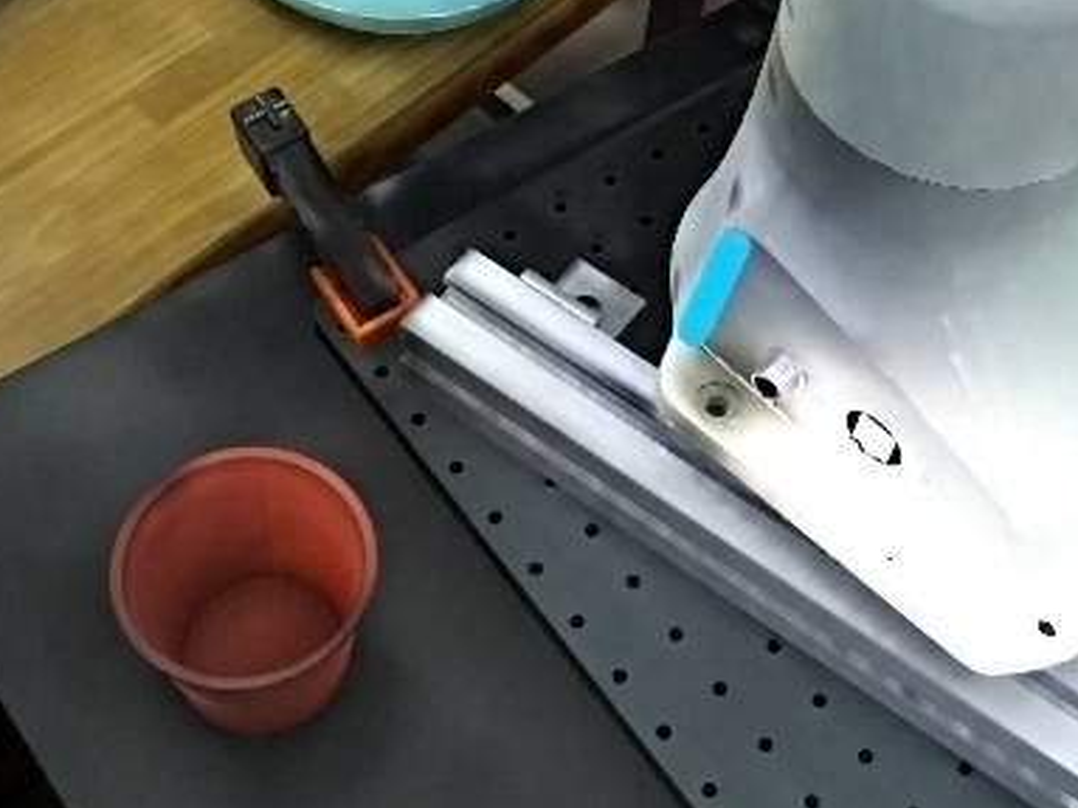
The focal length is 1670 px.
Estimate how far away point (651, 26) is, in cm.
128.6
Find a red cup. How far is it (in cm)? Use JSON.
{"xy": [291, 592], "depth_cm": 59.7}
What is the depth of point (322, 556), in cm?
57.8
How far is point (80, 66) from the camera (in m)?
0.773
